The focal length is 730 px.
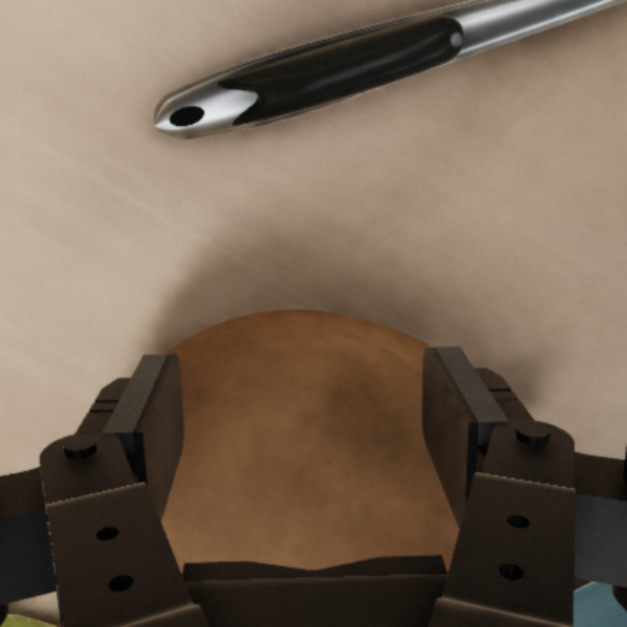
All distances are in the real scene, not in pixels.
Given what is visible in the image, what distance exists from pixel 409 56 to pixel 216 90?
2.28 inches

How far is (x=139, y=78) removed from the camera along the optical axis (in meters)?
0.22

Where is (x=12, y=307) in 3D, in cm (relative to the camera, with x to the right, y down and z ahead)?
(-10.7, -0.2, 25.8)

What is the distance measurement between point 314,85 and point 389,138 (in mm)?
37

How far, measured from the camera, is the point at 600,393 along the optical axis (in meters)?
0.29

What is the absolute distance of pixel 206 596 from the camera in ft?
0.27

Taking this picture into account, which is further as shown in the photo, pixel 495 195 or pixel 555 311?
pixel 555 311

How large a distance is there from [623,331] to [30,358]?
0.720ft

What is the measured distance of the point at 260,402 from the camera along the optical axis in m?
0.18

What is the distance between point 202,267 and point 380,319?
6.7 cm

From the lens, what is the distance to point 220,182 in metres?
0.24

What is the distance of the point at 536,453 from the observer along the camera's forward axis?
4.30 inches

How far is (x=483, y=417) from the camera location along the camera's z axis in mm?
122

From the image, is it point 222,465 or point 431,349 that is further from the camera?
point 222,465

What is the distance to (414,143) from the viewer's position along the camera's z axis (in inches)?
9.21

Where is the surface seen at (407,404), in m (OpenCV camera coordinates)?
(0.024, 0.023, 0.189)

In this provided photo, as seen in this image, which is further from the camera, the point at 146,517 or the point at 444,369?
the point at 444,369
